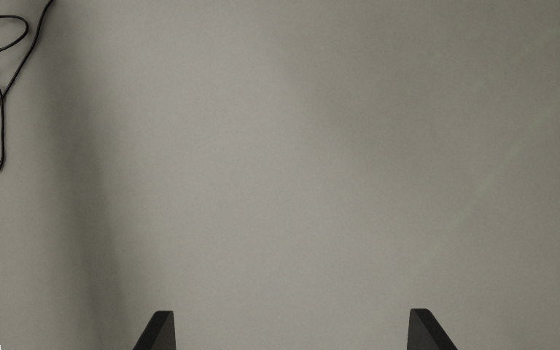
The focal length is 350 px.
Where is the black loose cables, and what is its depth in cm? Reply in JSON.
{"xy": [1, 162], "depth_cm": 54.7}
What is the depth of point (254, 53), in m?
0.479
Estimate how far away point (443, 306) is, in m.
0.367
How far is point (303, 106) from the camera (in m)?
0.447
